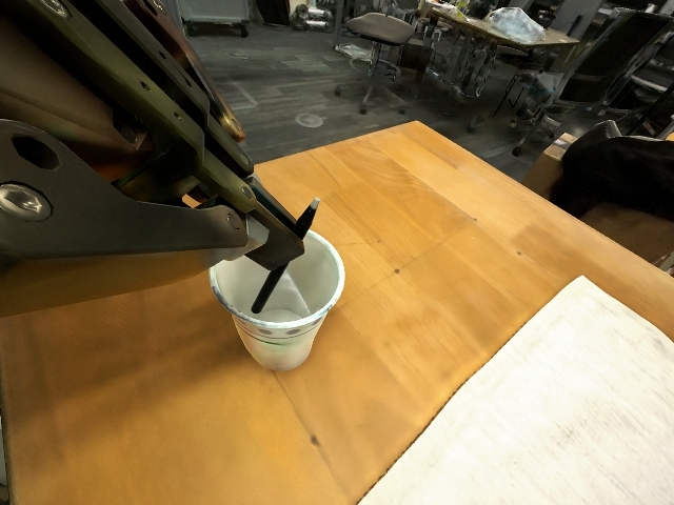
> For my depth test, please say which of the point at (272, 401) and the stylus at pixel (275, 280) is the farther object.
point at (272, 401)
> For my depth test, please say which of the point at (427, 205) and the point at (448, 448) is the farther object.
point at (427, 205)
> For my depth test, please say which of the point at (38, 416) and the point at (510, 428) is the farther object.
point at (510, 428)
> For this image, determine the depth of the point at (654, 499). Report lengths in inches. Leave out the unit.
7.6
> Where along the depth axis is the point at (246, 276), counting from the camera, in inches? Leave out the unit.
7.8
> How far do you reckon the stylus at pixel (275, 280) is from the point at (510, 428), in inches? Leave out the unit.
8.1
